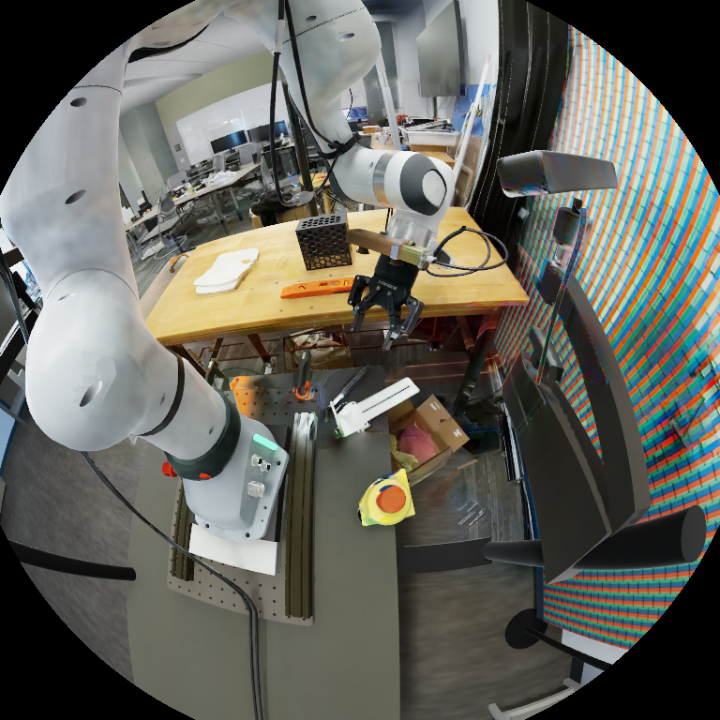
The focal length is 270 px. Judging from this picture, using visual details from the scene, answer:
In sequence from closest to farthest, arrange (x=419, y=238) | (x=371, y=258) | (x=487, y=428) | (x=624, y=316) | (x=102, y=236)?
1. (x=102, y=236)
2. (x=419, y=238)
3. (x=624, y=316)
4. (x=371, y=258)
5. (x=487, y=428)

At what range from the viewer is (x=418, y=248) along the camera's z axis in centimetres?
34.6

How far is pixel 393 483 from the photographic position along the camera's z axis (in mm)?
367

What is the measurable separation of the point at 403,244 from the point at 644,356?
61.2cm

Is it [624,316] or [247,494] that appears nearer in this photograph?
[247,494]

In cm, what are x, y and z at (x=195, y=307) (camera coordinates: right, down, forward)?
(-51.3, -16.5, 73.4)

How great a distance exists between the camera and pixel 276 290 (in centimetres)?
71.5

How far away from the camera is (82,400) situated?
98 millimetres

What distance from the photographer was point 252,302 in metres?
0.698

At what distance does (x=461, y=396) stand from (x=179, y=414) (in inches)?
41.86

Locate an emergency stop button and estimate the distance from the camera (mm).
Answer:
(388, 494), 331 mm

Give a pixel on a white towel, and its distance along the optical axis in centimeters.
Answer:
(213, 282), 77.1 centimeters

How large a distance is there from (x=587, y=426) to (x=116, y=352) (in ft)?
3.252

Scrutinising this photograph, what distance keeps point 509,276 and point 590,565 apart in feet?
2.323

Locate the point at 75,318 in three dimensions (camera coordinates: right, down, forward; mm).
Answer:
(-170, -25, 98)

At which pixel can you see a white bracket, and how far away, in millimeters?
(349, 417), 506 millimeters

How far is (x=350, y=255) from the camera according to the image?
714 mm

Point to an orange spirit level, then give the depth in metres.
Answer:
(330,288), 0.658 metres

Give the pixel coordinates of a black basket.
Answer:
(325, 227)

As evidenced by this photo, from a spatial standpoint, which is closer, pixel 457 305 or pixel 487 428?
pixel 457 305

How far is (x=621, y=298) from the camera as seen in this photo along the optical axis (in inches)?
17.45

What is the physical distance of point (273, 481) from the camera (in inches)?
15.30
